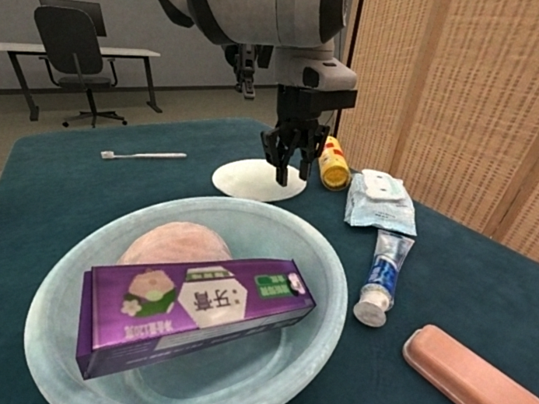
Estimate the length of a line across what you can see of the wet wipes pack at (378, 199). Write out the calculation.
Real size: about 11.9 cm
Opposite edges: (347, 195), (412, 205)
Apparent size = sqrt((412 - 347)^2 + (205 - 195)^2) = 66 px
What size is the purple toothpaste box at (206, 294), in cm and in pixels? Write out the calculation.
Real size: about 18.5 cm
Opposite edges: (78, 325), (300, 273)
Apparent size = sqrt((300 - 78)^2 + (325 - 273)^2) = 228 px
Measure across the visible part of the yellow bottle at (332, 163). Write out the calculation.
Real size: about 5.7 cm
Opposite edges: (319, 168), (344, 159)
Apparent size = sqrt((344 - 319)^2 + (168 - 159)^2) = 27 px
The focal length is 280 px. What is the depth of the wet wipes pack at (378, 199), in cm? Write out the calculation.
Distance = focal length * real size / apparent size = 280 * 11.9 / 66 = 50.5 cm
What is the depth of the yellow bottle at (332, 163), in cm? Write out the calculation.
Distance = focal length * real size / apparent size = 280 * 5.7 / 27 = 59.1 cm
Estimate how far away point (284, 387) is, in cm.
17.0
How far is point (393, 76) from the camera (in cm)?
121.6
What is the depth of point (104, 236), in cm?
28.4
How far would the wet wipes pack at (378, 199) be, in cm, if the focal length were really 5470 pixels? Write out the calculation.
Distance = focal length * real size / apparent size = 5470 * 11.9 / 66 = 986.3 cm
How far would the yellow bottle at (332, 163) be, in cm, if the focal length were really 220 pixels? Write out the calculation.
Distance = focal length * real size / apparent size = 220 * 5.7 / 27 = 46.4 cm
